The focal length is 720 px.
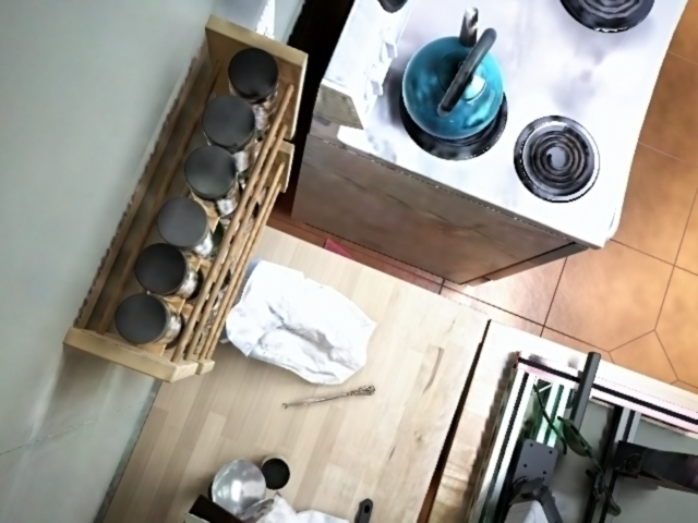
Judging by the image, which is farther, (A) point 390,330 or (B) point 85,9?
(A) point 390,330

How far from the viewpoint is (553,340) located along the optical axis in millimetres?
2355

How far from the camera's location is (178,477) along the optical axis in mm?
1283

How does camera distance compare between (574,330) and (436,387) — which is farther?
(574,330)

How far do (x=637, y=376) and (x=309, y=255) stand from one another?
71.0cm

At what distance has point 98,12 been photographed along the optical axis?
41.5 cm

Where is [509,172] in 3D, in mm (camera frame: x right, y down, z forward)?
(320, -177, 1434)

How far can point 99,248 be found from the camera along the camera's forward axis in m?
0.611

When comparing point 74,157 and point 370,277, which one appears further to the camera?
point 370,277

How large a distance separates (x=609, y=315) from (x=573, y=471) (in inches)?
42.76

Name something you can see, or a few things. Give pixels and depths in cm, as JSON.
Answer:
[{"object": "blue kettle", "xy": [450, 116], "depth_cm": 133.0}, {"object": "large white cloth", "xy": [325, 318], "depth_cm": 123.5}, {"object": "spice jar", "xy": [165, 321], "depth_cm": 60.7}, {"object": "wooden spice shelf", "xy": [225, 35], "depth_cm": 66.4}]

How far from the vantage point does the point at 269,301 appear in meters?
1.181

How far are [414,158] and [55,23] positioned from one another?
1.087 metres

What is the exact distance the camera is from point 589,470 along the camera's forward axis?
141.4 cm

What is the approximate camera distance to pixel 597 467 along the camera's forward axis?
1.340 metres

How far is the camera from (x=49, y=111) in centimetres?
40.3

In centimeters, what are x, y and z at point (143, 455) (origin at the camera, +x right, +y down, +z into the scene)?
(-36.6, 34.6, 128.1)

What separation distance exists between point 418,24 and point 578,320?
4.260 ft
